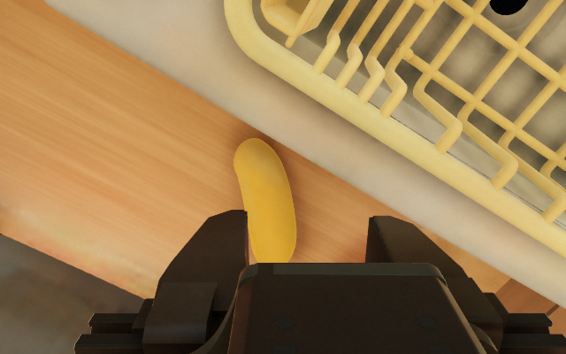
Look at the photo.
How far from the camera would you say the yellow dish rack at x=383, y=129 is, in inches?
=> 5.0 in
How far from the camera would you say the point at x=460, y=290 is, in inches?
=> 3.3 in
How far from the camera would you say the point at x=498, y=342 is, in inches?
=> 3.0 in
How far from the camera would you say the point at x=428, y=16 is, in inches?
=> 5.9 in
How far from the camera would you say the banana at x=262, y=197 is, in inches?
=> 8.1 in
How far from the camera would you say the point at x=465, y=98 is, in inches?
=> 6.8 in
